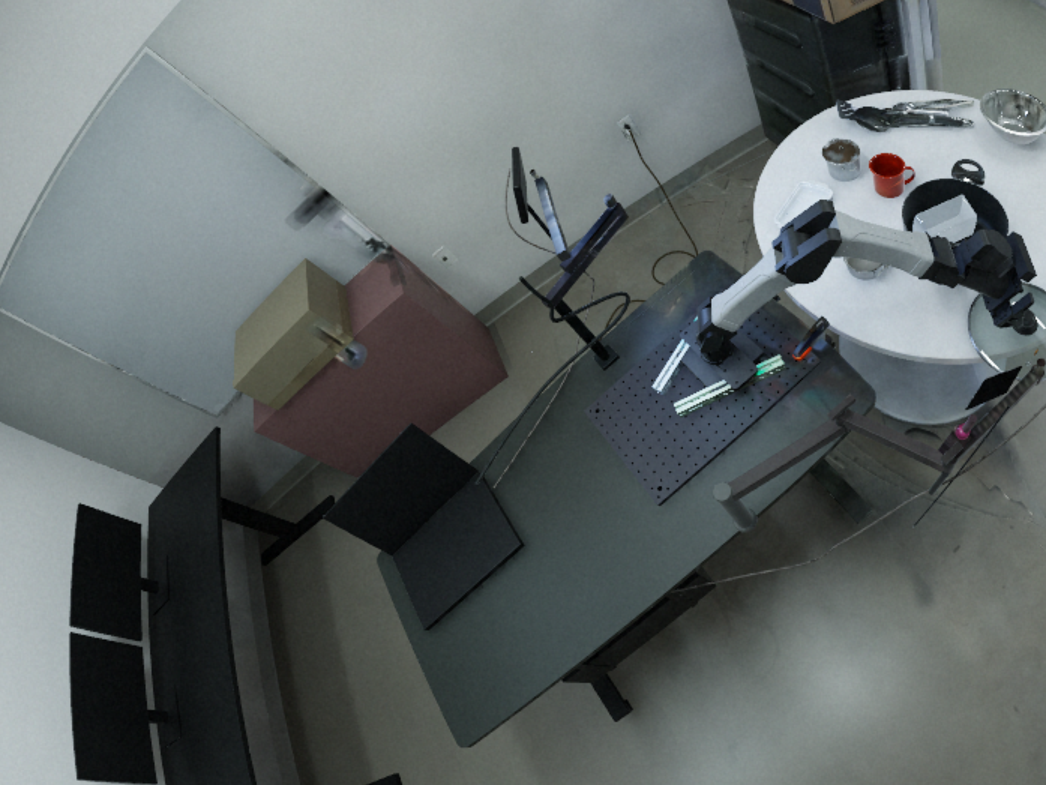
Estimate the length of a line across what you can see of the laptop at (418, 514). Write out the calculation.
Actual size ≈ 38.3 cm
Endpoints: (372, 463), (482, 583)
Apparent size = √((482 - 372)² + (583 - 463)²) = 163 px
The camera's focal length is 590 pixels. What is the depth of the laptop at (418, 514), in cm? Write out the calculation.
Distance from the camera = focal length · actual size / apparent size = 590 · 38.3 / 163 = 138.6 cm
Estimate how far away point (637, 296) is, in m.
2.38
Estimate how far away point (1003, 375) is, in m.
0.62
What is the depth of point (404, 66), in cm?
158.7
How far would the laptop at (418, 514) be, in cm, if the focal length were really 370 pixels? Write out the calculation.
Distance from the camera = focal length · actual size / apparent size = 370 · 38.3 / 163 = 86.9 cm
